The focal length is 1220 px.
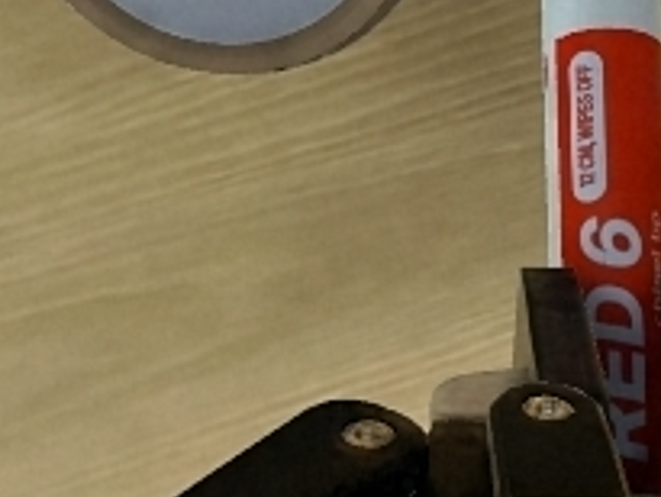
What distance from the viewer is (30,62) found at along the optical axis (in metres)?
0.379

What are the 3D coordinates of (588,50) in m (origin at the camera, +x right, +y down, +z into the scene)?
(0.037, -0.028, 0.171)

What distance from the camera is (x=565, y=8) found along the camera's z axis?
0.175m

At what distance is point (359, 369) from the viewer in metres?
0.452

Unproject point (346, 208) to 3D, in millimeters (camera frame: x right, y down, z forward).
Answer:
(6, -14, 406)

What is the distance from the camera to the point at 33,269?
0.432 metres

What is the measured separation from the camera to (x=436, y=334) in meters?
0.439

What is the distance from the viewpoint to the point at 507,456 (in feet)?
0.377

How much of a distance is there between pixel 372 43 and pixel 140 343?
15.2 cm

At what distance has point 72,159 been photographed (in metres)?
0.401

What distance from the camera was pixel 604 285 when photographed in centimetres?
16.2

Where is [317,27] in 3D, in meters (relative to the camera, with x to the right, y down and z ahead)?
(-0.002, -0.041, 0.224)

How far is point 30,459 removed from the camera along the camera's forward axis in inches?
19.51
